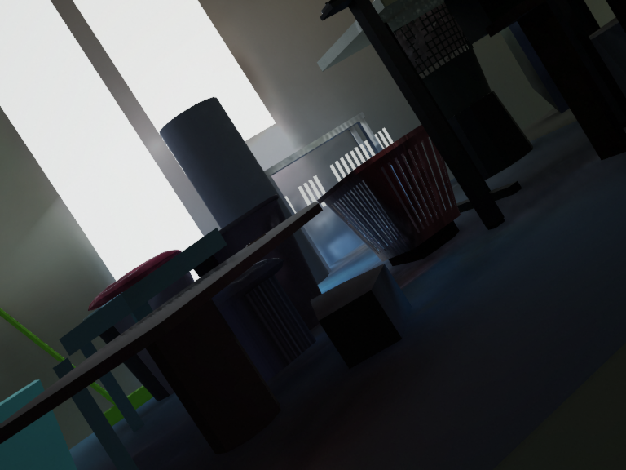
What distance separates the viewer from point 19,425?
3.683 feet

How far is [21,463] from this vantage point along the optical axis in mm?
2195

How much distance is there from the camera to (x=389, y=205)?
84.52 inches

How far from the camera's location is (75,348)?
1760 millimetres

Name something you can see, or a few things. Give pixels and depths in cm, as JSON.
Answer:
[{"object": "dark reddish basket", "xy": [377, 167], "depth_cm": 211.3}, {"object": "teal bench", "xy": [96, 324], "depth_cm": 168.8}, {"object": "green broom handle", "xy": [15, 324], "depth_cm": 290.4}, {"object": "dark block", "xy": [363, 302], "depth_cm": 152.2}, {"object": "dark brown furniture", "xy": [217, 410], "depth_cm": 149.9}]

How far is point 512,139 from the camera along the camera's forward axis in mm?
2992

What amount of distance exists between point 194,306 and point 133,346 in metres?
0.13

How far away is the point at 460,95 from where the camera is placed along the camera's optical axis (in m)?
2.98

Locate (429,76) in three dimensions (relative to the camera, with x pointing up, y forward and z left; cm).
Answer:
(66.0, 298.3, -48.7)

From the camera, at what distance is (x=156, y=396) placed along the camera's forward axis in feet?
8.84

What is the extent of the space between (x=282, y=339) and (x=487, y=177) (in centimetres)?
143.6

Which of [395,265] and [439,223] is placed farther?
[395,265]

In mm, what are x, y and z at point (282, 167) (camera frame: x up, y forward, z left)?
(307, 3273, 140)

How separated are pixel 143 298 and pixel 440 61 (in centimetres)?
184.2

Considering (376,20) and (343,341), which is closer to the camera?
(343,341)

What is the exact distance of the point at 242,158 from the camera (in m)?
3.08

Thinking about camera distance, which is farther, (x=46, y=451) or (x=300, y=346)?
(x=46, y=451)

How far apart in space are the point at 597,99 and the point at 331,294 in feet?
2.90
